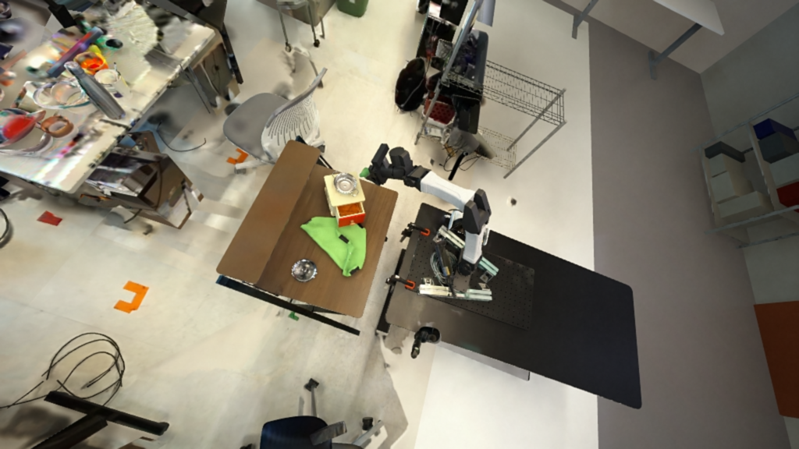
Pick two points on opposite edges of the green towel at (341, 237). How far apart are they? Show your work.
Physical span ~ 27.9 cm
Endpoints: (322, 216), (363, 262)
Apparent span = sqrt((363 - 322)**2 + (262 - 216)**2) = 62 px
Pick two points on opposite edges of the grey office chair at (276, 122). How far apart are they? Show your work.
Physical span ~ 54.8 cm
Endpoints: (225, 136), (318, 111)
Apparent span = sqrt((318 - 225)**2 + (136 - 111)**2) = 96 px
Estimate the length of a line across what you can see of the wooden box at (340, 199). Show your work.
Physical span ~ 16.6 cm
Endpoints: (328, 203), (363, 194)
Apparent span = sqrt((363 - 328)**2 + (203 - 194)**2) = 36 px
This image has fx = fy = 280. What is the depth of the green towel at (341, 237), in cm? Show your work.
Depth = focal length * physical span / apparent span = 280 * 27.9 / 62 = 126.0 cm
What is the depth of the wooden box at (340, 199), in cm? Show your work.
Depth = focal length * physical span / apparent span = 280 * 16.6 / 36 = 129.1 cm
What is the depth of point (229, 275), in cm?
96.6
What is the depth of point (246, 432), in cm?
145.6
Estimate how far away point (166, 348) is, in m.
1.506
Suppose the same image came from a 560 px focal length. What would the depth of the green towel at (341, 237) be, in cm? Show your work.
Depth = focal length * physical span / apparent span = 560 * 27.9 / 62 = 252.0 cm
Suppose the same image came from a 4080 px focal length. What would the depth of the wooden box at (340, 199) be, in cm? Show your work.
Depth = focal length * physical span / apparent span = 4080 * 16.6 / 36 = 1881.3 cm
